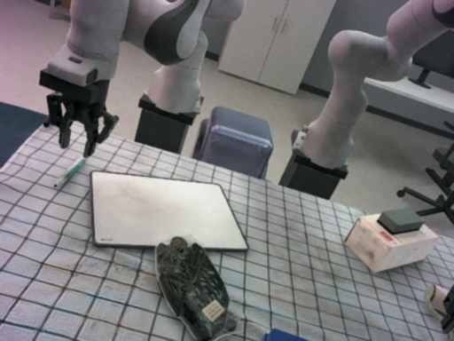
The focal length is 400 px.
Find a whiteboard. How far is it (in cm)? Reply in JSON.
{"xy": [175, 209], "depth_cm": 83.1}
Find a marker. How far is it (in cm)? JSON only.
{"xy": [63, 176], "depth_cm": 79.1}
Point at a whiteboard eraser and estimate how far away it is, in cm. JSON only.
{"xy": [408, 218], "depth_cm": 91.6}
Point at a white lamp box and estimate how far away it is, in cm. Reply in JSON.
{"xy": [379, 240], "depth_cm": 86.5}
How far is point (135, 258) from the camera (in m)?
0.69
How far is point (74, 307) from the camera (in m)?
0.57
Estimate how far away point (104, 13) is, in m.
0.63
